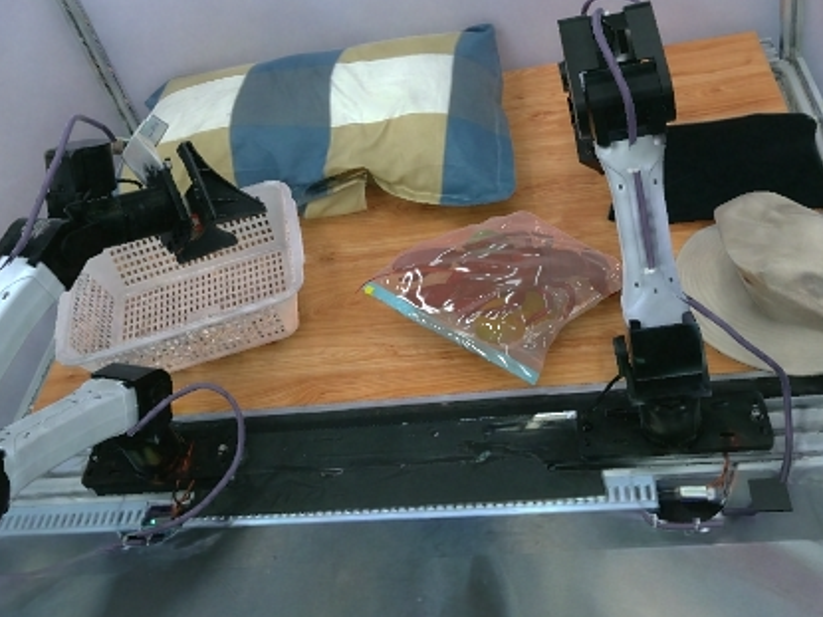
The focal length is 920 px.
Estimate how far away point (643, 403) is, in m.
0.952
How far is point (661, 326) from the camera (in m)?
0.919
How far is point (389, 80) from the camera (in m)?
1.484
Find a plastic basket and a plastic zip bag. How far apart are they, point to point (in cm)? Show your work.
Plastic basket: pixel (106, 268), depth ≈ 142.4 cm
Plastic zip bag: pixel (526, 270), depth ≈ 112.8 cm
Difference across the image ≈ 59.8 cm
Depth difference = 142.4 - 112.8 = 29.6 cm
Distance = sqrt(difference across the image^2 + depth difference^2) = sqrt(59.8^2 + 29.6^2) = 66.7 cm
